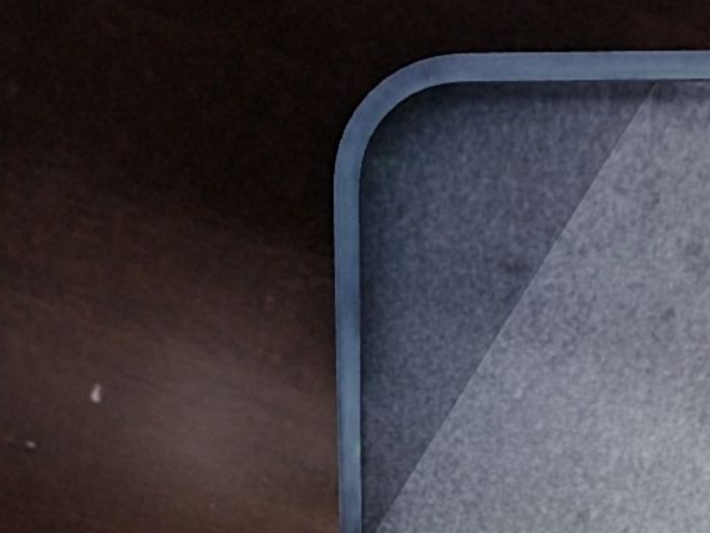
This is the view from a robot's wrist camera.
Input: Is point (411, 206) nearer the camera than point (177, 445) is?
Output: yes
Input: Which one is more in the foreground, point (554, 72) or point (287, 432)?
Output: point (554, 72)
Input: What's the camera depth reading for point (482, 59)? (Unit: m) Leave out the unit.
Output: 0.071
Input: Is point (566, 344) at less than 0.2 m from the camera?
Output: yes
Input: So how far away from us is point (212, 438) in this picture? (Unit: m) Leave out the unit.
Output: 0.149
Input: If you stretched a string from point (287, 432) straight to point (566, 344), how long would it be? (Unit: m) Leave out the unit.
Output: 0.082
